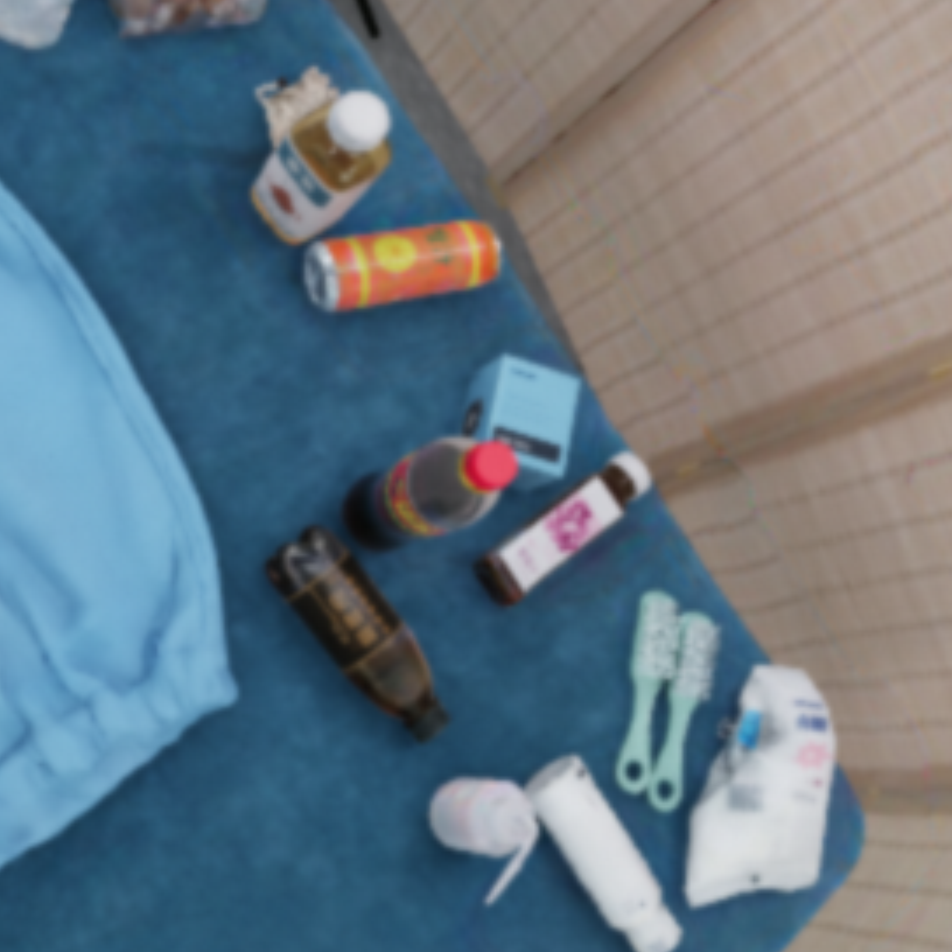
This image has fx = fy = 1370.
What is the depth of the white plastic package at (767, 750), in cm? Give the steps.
Actual size ≈ 18.7 cm
Edges: (747, 892), (780, 665)
Apparent size = √((780 - 747)² + (892 - 665)²) = 229 px
Distance from the camera = focal length × actual size / apparent size = 1370 × 18.7 / 229 = 111.9 cm
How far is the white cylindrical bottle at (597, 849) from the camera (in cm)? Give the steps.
Actual size ≈ 13.8 cm
Edges: (545, 767), (643, 921)
Apparent size = √((643 - 545)² + (921 - 767)²) = 183 px
Distance from the camera = focal length × actual size / apparent size = 1370 × 13.8 / 183 = 103.3 cm
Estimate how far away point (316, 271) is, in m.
1.090
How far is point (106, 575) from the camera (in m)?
0.953
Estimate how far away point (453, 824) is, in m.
0.997
